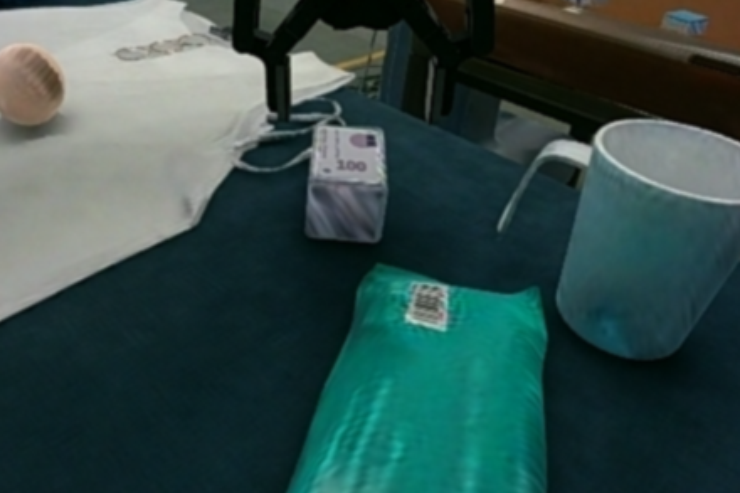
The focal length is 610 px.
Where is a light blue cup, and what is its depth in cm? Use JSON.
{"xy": [680, 194], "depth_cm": 25.1}
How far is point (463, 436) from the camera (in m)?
0.223
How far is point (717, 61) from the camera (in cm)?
77.4
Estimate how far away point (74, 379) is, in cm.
28.4
